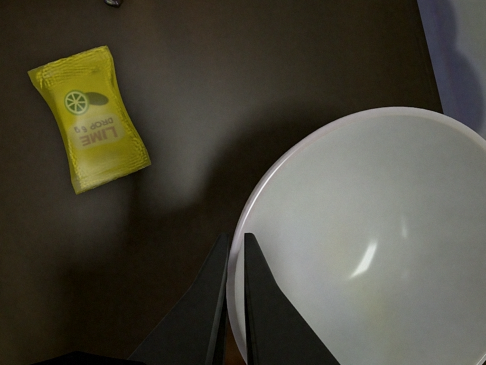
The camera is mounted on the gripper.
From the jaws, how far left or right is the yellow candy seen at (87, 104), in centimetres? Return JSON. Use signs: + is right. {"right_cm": -6.9}
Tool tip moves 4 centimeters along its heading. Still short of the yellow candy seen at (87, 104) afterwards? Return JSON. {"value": true}
